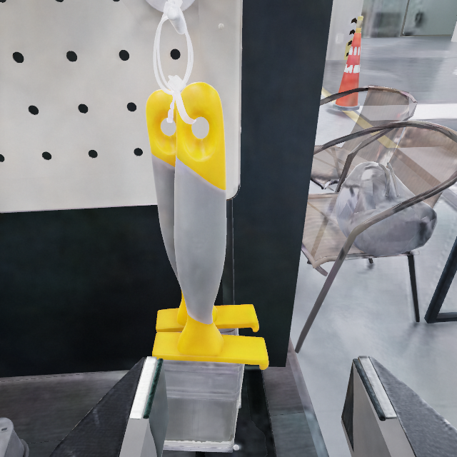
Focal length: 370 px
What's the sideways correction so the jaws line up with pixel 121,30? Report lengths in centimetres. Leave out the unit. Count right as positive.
-6.8
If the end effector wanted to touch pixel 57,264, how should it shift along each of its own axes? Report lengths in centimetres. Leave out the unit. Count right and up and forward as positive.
-17.4, -8.8, 21.9
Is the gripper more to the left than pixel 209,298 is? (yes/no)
no
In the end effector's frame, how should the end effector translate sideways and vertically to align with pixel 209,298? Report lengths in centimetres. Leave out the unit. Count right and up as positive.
-1.8, -1.4
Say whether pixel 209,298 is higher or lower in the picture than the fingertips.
higher
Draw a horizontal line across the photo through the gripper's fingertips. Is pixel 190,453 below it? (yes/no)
yes
